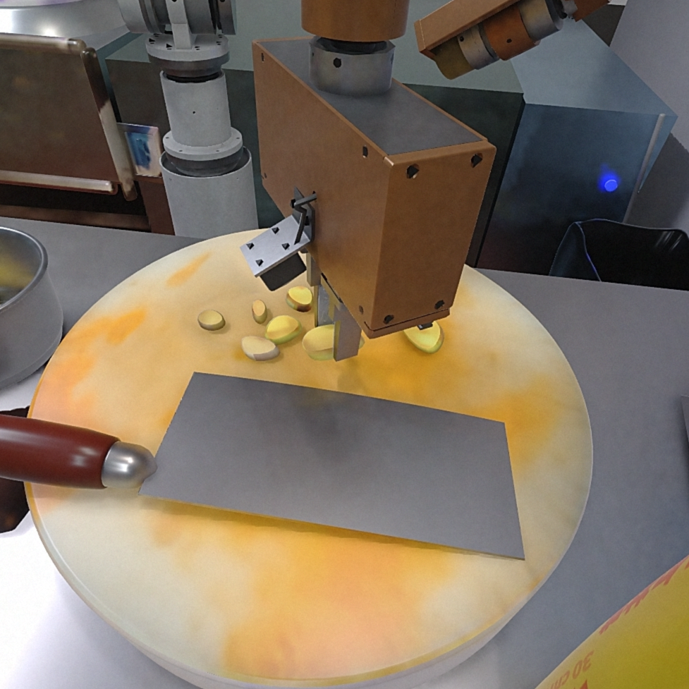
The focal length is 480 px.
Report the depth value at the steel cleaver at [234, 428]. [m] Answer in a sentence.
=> Its depth is about 0.290 m.
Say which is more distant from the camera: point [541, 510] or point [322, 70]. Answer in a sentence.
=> Point [541, 510], it's more distant.
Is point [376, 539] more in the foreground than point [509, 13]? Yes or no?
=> yes
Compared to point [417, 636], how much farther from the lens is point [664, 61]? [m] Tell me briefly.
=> Roughly 1.224 m farther from the camera.
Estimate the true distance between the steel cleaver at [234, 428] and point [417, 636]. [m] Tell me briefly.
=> ~0.147 m
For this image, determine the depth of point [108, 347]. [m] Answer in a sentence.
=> I'd estimate 0.347 m.
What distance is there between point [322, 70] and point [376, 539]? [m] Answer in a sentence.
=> I get 0.229 m.
